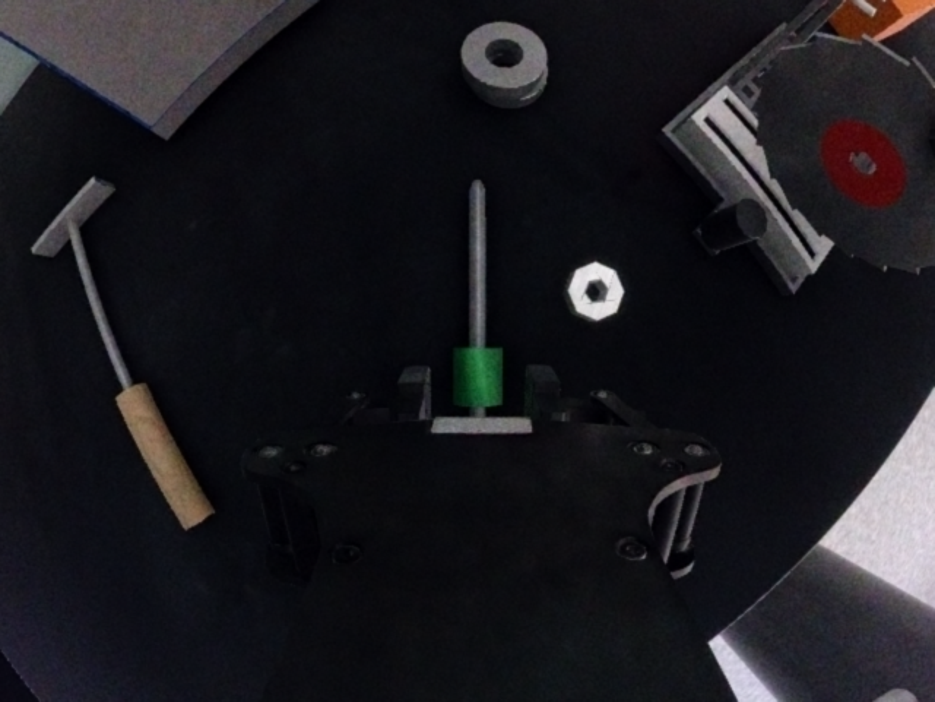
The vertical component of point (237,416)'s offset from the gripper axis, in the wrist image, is 26 millimeters down.
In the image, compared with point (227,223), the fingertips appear lower.
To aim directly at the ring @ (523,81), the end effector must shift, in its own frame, up.
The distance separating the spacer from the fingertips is 73 millimeters.
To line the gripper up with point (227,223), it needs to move 117 millimeters left.
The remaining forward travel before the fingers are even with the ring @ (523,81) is 44 millimeters.
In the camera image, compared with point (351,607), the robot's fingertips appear higher.
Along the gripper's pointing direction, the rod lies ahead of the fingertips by 25 millimeters.
